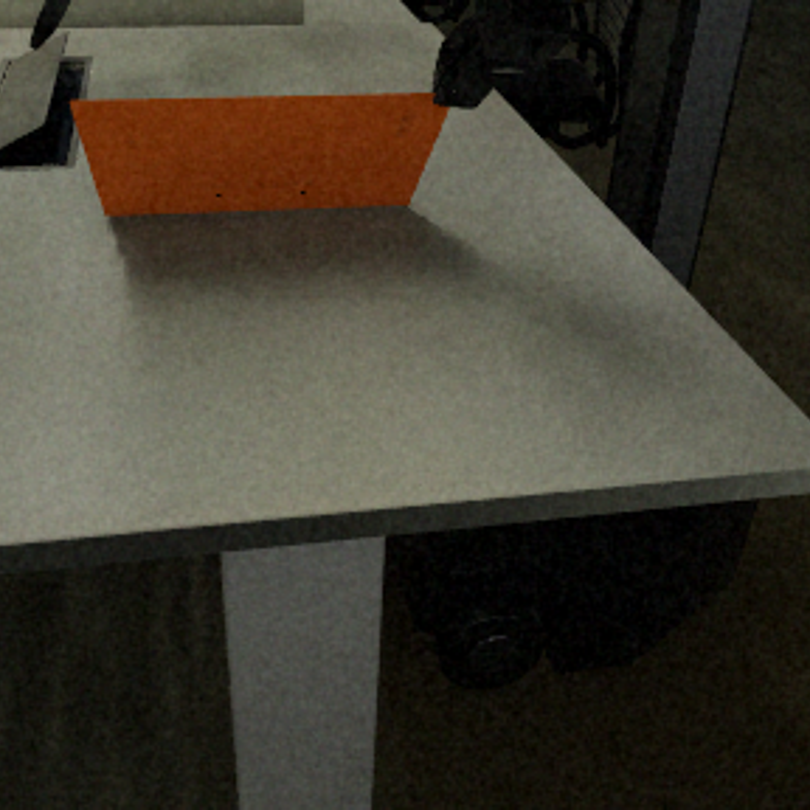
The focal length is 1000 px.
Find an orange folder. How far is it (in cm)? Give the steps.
Position in the image: (133, 136)
Edge pixels: (87, 158), (432, 150)
Size in the image = √((432 − 87)² + (158 − 150)²) = 345 px
True size ≈ 34.0 cm
Depth = focal length × true size ÷ size in the image = 1000 × 34.0 ÷ 345 = 98.6 cm
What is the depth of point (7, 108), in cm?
134.5
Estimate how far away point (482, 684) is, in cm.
158.4
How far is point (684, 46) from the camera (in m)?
1.280
